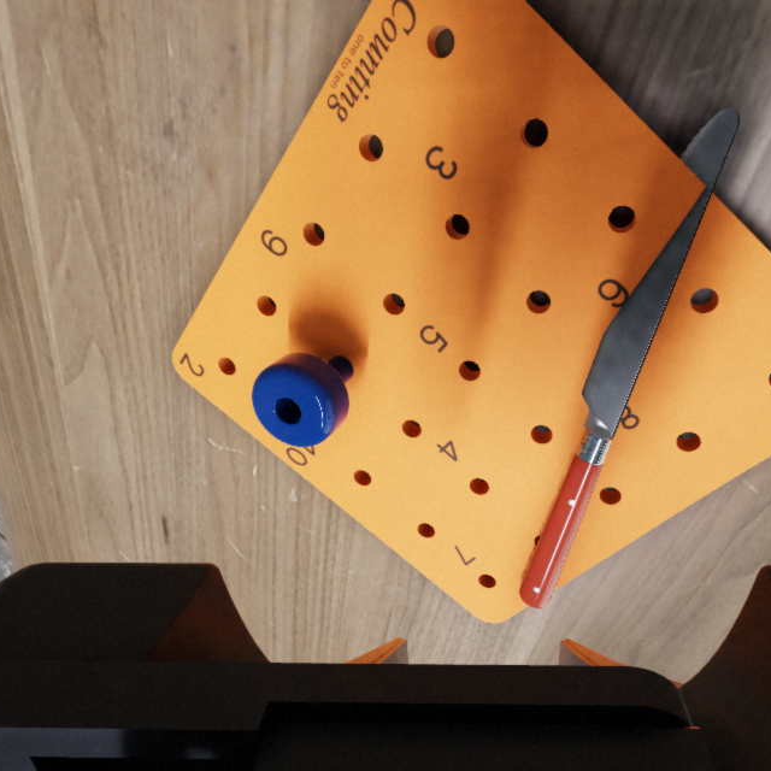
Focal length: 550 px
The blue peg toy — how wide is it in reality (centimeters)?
3.5
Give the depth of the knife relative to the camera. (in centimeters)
23.1
